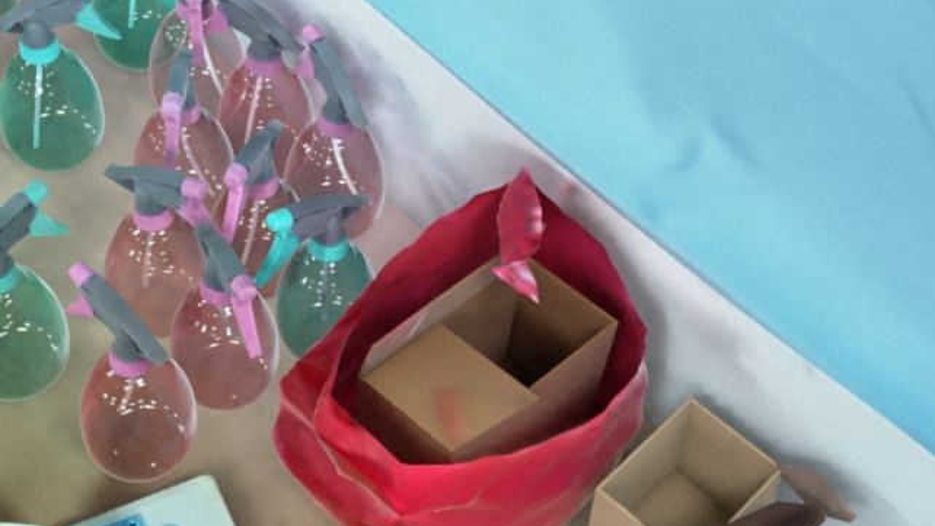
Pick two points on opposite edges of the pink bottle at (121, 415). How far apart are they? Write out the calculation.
Physical size ≈ 8.9 cm
Opposite edges: (80, 411), (198, 425)
Size in pixels = √((198 - 80)² + (425 - 411)²) = 119 px
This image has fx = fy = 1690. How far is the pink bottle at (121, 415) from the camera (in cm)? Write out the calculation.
Distance from the camera = focal length × physical size / size in pixels = 1690 × 8.9 / 119 = 126.4 cm
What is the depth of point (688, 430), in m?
1.311
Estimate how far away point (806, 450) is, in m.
1.251
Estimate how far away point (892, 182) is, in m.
1.103
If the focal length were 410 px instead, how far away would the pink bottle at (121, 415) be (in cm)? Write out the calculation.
Distance from the camera = focal length × physical size / size in pixels = 410 × 8.9 / 119 = 30.7 cm
